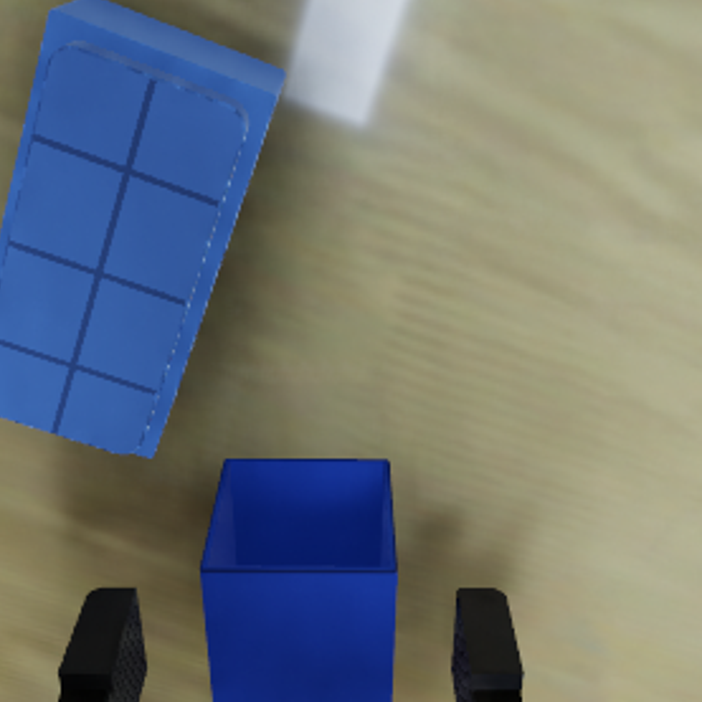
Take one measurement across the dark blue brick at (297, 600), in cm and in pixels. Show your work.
Real span ≈ 3.1 cm
Edge pixels: (202, 600), (394, 600)
Apparent span = 394 - 202 = 192 px
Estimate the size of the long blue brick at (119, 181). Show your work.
Real span ≈ 6.4 cm
Edge pixels: (35, 428), (173, 25)
Apparent span = √((173 - 35)² + (428 - 25)²) = 426 px
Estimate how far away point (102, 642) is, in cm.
13.2
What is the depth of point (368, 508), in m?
0.17
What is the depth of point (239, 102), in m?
0.12
